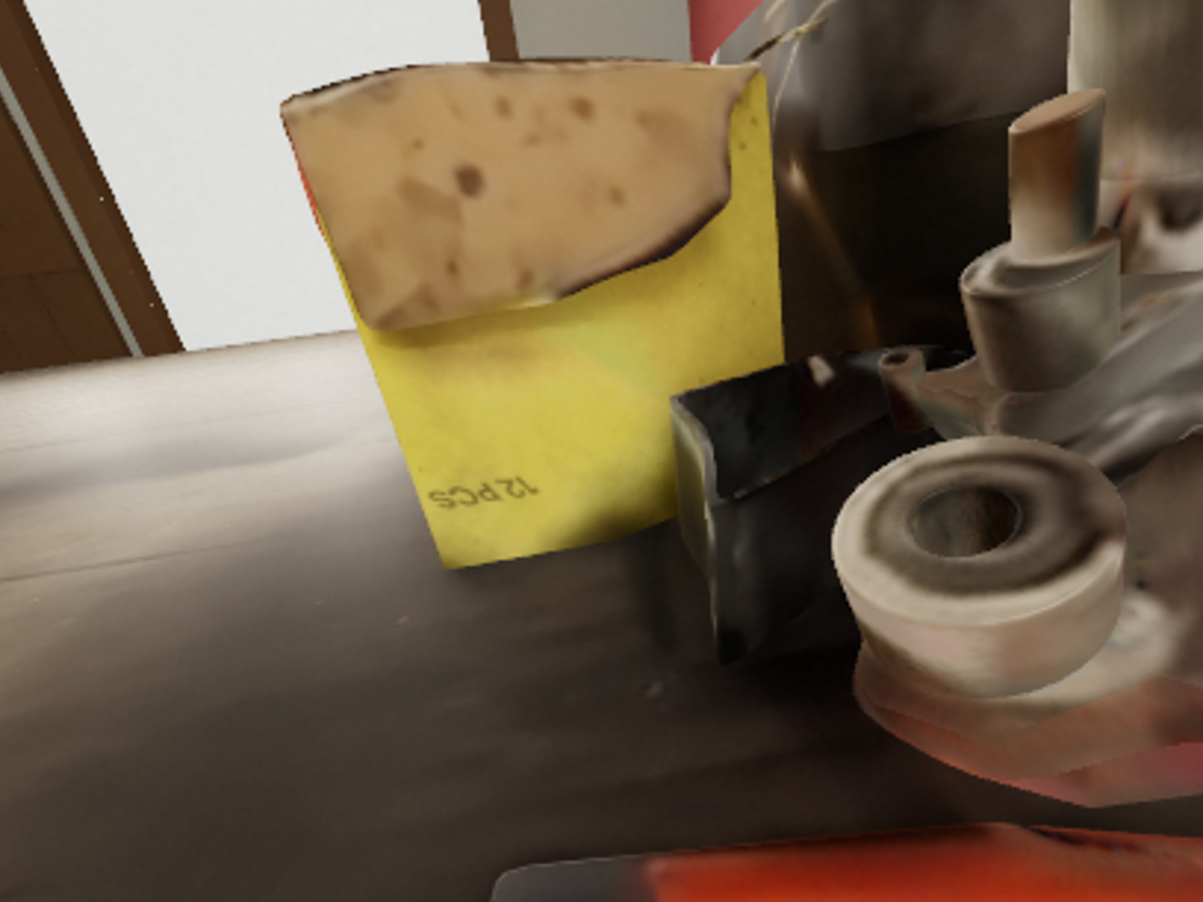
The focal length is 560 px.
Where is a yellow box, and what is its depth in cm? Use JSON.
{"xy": [582, 313], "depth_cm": 21.0}
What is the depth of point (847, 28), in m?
0.202
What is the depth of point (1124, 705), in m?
0.074
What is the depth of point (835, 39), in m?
0.207
